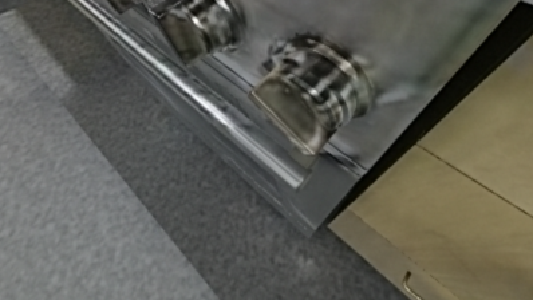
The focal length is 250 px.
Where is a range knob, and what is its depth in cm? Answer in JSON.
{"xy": [306, 78], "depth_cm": 10.1}
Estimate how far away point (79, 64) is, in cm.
124.9
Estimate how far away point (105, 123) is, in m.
1.067
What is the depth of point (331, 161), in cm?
21.2
